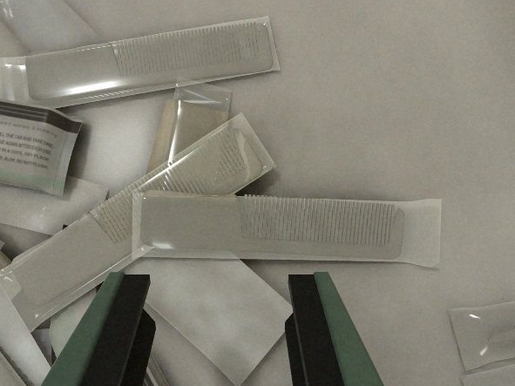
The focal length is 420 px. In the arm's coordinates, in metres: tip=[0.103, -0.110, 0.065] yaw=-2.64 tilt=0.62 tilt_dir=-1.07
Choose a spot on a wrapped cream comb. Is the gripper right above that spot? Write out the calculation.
Wrapped cream comb: at (223, 165)
Where the gripper would land: (225, 289)
Offset right in the image ≈ -0.002 m
Offset up in the image ≈ 0.064 m
Image right, in the arm's axes = (cos(yaw), sin(yaw)) = (cos(-2.64), sin(-2.64)) = (-0.877, -0.481)
Image up, in the arm's axes = (-sin(yaw), cos(yaw)) = (0.481, -0.877)
Move = offset right × image right + offset up × image up = -0.002 × (-0.877, -0.481) + 0.064 × (0.481, -0.877) = (0.033, -0.055) m
Goal = tip + move = (0.103, -0.110) + (0.033, -0.055) = (0.136, -0.165) m
Length of the move = √(0.033² + (-0.055)²) = 0.064 m
Lined up (within 0.02 m)? 0.064 ≥ 0.02, so no
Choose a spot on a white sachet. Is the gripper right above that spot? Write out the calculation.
White sachet: at (42, 16)
Where the gripper would land: (225, 289)
Offset right in the image ≈ -0.106 m
Offset up in the image ≈ 0.154 m
Image right, in the arm's axes = (cos(yaw), sin(yaw)) = (cos(-2.64), sin(-2.64)) = (-0.877, -0.481)
Image up, in the arm's axes = (-sin(yaw), cos(yaw)) = (0.481, -0.877)
Move = offset right × image right + offset up × image up = -0.106 × (-0.877, -0.481) + 0.154 × (0.481, -0.877) = (0.167, -0.084) m
Goal = tip + move = (0.103, -0.110) + (0.167, -0.084) = (0.270, -0.194) m
Length of the move = √(0.167² + (-0.084)²) = 0.187 m
Lined up (within 0.02 m)? 0.187 ≥ 0.02, so no
